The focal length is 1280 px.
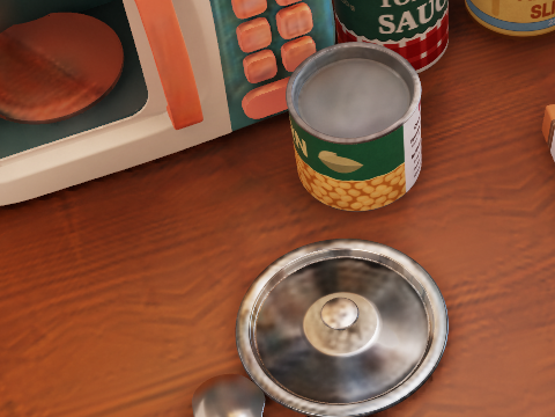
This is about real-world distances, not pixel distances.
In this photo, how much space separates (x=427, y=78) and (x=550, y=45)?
0.072 meters

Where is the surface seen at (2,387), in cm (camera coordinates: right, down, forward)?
(-13.0, 8.5, 60.4)

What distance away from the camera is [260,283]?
2.034 feet

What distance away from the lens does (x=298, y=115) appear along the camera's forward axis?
2.027ft

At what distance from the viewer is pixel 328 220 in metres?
0.646

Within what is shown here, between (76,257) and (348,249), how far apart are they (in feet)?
0.454

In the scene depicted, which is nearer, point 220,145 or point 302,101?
point 302,101

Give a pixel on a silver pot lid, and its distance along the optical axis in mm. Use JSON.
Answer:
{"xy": [354, 315], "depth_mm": 592}

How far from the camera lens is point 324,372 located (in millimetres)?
587

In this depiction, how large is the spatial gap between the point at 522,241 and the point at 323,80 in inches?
4.99

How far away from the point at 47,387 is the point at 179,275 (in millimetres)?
85

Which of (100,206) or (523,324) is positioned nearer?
(523,324)

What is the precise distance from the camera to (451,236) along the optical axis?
2.073ft

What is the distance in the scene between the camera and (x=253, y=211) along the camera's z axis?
655mm

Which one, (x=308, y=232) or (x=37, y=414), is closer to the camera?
(x=37, y=414)

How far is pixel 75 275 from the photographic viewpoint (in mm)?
641

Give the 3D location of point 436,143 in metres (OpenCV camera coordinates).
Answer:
(0.084, -0.034, 0.671)

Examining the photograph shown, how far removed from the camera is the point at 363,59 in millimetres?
645
